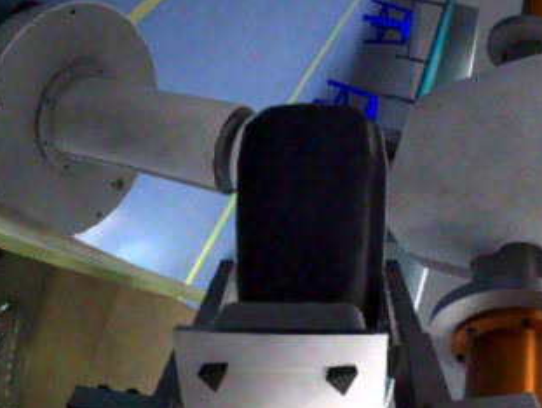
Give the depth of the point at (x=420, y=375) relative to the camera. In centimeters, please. 8.7 centimeters from the camera.
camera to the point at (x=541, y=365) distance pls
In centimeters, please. It's about 26.8 centimeters away.
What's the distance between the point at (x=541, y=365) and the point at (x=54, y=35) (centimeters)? 94.1 centimeters
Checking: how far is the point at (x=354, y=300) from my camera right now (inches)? 4.9 inches.
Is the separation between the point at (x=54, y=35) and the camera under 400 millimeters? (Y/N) N
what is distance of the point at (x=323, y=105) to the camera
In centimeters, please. It's roughly 13.1 centimeters from the lens.
